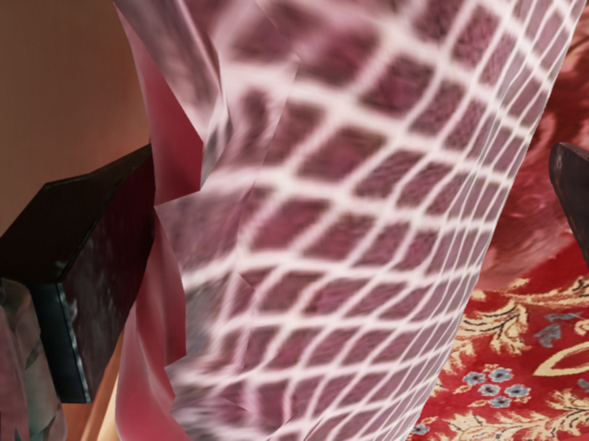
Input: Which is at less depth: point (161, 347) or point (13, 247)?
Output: Point (13, 247)
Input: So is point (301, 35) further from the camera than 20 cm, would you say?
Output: No
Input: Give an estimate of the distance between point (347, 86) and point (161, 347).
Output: Roughly 8.5 cm
